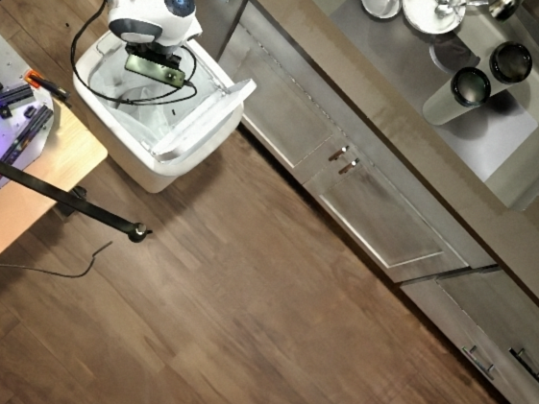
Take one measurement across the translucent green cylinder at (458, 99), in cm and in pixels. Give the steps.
Physical size ≈ 8.5 cm
Edge pixels: (444, 84), (468, 110)
Size in the image = sqrt((468 - 444)^2 + (110 - 84)^2) = 35 px
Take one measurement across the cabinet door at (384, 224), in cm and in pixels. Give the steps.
Physical size ≈ 41.0 cm
Edge pixels: (328, 165), (432, 274)
Size in the image = sqrt((432 - 328)^2 + (274 - 165)^2) = 151 px
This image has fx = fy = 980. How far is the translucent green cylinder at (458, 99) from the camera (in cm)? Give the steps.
Depth = focal length * physical size / size in the image = 980 * 8.5 / 35 = 238.0 cm
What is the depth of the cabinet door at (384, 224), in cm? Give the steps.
Depth = focal length * physical size / size in the image = 980 * 41.0 / 151 = 266.1 cm
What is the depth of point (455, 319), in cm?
282.1
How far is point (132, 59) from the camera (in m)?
2.152
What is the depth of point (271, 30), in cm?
227.4
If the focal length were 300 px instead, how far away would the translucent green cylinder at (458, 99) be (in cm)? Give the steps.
Depth = focal length * physical size / size in the image = 300 * 8.5 / 35 = 72.9 cm
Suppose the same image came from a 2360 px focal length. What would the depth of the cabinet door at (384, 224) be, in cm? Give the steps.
Depth = focal length * physical size / size in the image = 2360 * 41.0 / 151 = 640.8 cm
